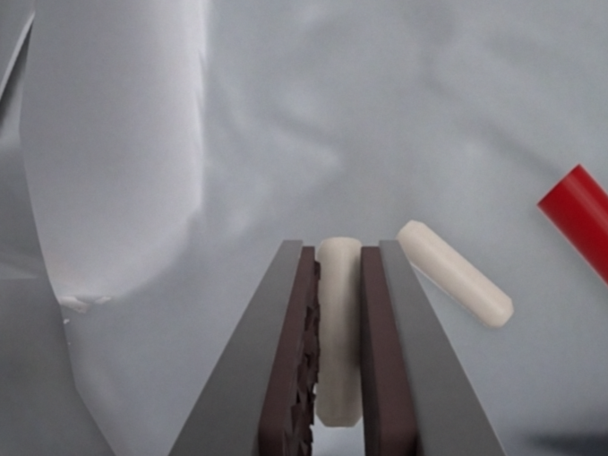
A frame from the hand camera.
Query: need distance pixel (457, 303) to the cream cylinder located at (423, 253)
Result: 1.5cm
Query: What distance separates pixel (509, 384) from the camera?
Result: 12.5cm
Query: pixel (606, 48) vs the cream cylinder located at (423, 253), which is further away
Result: pixel (606, 48)
